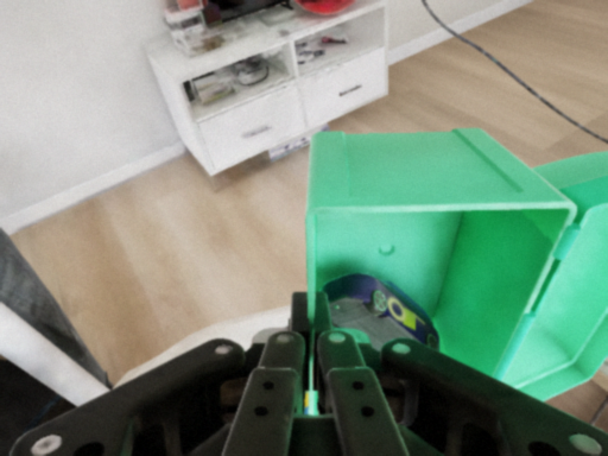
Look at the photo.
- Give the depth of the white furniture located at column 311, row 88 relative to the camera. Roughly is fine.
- It's 203 centimetres away.
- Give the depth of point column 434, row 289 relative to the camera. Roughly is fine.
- It's 22 centimetres away.
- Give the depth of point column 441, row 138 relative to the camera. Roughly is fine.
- It's 16 centimetres away.
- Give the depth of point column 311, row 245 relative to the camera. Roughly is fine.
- It's 12 centimetres away.
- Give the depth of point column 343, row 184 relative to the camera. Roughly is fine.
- It's 13 centimetres away.
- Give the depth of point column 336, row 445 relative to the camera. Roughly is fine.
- It's 9 centimetres away.
